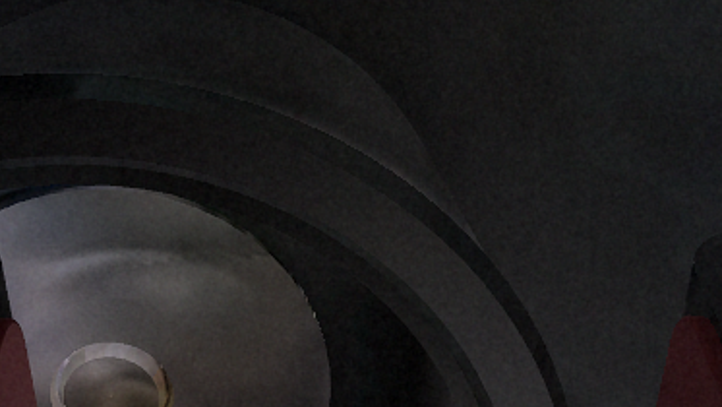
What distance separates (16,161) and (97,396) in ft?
0.461

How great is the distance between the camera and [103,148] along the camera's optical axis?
200mm

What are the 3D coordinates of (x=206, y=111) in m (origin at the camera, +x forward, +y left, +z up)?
(0.198, 0.032, 0.019)

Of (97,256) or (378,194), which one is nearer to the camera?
(378,194)

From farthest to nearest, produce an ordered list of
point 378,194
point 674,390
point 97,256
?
point 97,256 > point 378,194 > point 674,390

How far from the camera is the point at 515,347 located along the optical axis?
0.225 metres

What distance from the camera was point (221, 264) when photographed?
308 mm

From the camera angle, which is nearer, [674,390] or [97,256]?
[674,390]

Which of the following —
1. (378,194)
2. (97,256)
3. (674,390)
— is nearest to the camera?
(674,390)

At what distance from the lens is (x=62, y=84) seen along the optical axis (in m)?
0.196

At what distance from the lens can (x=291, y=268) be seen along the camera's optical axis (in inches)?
12.49

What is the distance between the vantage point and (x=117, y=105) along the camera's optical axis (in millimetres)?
195

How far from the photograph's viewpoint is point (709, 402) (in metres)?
0.124

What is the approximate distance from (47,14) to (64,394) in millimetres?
126

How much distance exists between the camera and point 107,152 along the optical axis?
0.201m

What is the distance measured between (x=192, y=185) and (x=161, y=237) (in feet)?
0.322

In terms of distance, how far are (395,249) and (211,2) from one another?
5.62 inches

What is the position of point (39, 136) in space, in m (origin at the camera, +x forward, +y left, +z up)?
(0.198, 0.068, 0.014)

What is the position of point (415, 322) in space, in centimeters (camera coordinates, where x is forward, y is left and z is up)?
(22.7, -1.3, -2.8)

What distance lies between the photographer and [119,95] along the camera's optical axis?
19.6cm

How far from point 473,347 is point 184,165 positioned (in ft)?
0.260

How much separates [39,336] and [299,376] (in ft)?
0.285
